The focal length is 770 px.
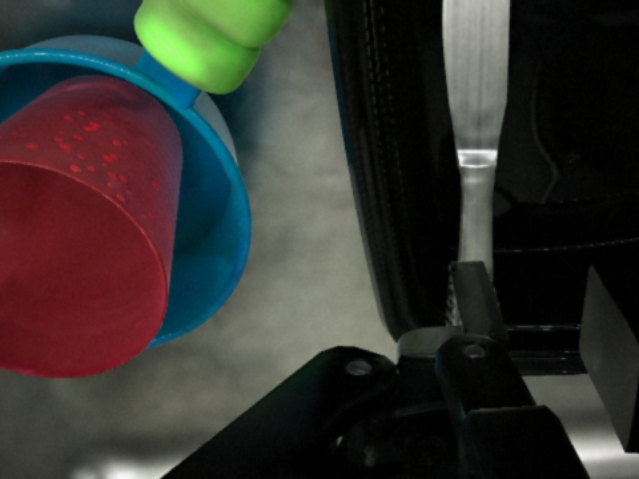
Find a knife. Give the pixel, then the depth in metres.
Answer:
(479, 28), 0.237 metres

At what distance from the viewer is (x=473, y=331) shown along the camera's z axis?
135 millimetres

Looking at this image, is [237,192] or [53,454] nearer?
[237,192]

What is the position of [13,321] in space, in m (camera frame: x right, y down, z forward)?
(-0.099, 0.027, 0.250)

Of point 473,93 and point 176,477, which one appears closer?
point 176,477

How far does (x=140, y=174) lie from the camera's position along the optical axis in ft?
0.74

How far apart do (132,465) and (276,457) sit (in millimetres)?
314

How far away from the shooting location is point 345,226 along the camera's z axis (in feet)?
1.02

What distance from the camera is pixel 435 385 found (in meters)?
0.12

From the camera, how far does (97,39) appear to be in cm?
25.9

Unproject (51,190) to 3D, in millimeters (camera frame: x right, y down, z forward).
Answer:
(-101, -18, 292)

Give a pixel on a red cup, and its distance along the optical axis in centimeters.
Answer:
[29, 237], 27.4 centimeters

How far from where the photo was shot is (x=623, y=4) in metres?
0.25

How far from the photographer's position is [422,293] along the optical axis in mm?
281

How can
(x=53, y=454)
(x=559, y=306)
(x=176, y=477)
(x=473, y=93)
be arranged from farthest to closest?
(x=53, y=454) > (x=559, y=306) > (x=473, y=93) > (x=176, y=477)

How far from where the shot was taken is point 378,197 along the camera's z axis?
9.71 inches

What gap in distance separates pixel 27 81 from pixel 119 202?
10.2cm

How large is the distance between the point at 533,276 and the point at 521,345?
3.2 centimetres

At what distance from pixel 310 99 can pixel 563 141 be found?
93 millimetres
